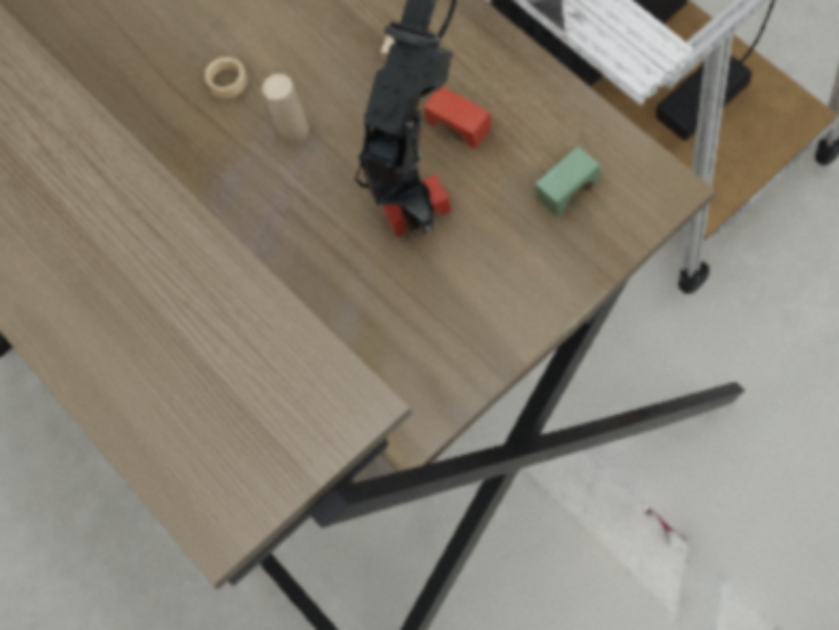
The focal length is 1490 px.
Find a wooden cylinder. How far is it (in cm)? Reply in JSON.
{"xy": [288, 98], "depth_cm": 144.8}
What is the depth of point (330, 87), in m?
1.552
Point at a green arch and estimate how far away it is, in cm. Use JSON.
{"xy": [558, 184], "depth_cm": 144.2}
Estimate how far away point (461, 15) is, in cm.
158.6
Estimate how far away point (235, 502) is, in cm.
120.2
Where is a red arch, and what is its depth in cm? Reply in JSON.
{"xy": [436, 108], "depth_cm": 149.3}
